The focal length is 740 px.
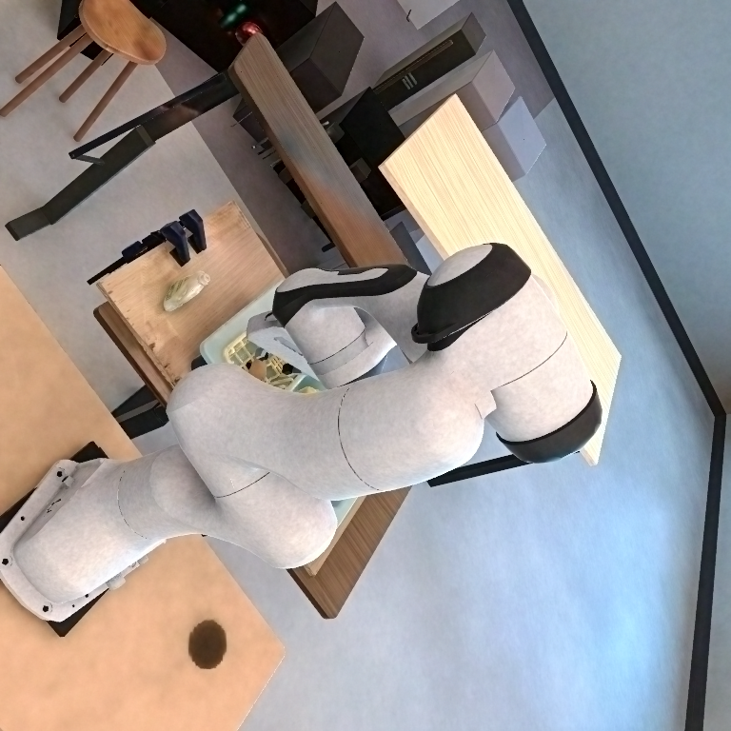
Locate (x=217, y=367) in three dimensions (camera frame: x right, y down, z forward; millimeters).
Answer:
(-160, 3, 800)

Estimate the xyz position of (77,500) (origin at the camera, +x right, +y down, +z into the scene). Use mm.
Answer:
(-363, 170, 933)

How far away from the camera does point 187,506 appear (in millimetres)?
859

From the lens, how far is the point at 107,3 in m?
1.74

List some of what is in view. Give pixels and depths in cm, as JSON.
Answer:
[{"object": "blue clamp", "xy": [175, 233], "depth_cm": 124.9}, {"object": "stool", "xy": [135, 42], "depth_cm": 177.0}]

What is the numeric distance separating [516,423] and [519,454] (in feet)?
0.15

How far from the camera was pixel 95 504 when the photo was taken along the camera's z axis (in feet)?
3.04

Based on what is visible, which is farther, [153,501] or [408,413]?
[153,501]

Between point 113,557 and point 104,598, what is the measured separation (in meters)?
0.13

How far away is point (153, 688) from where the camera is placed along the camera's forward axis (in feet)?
3.42

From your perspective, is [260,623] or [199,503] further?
[260,623]

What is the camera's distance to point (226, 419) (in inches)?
30.00

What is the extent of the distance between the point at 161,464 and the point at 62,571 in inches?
7.49

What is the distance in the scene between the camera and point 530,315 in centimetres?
63.6

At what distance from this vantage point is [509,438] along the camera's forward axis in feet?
2.26

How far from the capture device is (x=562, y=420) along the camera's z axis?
2.169 ft

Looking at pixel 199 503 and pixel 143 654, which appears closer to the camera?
pixel 199 503

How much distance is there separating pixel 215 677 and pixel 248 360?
0.51 m
